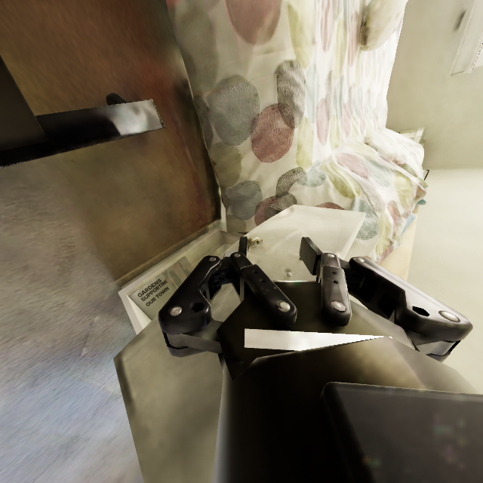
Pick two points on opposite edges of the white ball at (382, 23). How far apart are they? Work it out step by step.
True size: about 13.1 cm
Endpoints: (362, 16), (396, 29)
Apparent size = sqrt((396 - 362)^2 + (29 - 16)^2) = 36 px
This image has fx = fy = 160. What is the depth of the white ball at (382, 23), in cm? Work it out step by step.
Distance = focal length * true size / apparent size = 160 * 13.1 / 36 = 58.2 cm
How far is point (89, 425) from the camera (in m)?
0.631
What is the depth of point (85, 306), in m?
0.535
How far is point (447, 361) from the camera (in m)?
0.502
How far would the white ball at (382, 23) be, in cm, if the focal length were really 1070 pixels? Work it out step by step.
Distance = focal length * true size / apparent size = 1070 * 13.1 / 36 = 389.4 cm
